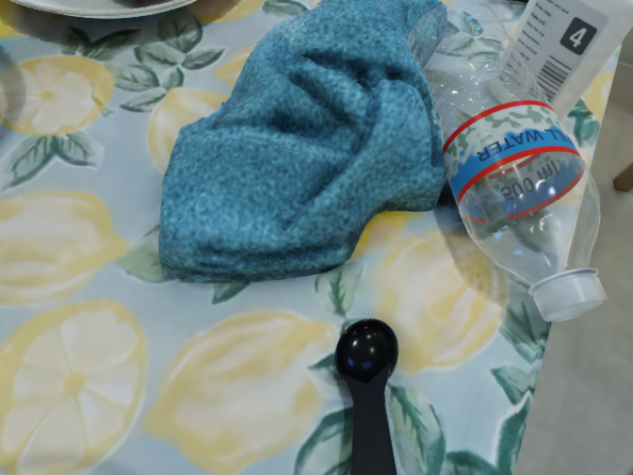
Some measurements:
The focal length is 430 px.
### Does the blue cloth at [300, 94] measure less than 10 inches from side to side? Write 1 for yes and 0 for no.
1

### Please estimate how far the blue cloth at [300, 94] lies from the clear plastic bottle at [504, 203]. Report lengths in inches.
4.7 inches.

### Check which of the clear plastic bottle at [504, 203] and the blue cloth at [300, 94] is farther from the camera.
The blue cloth.

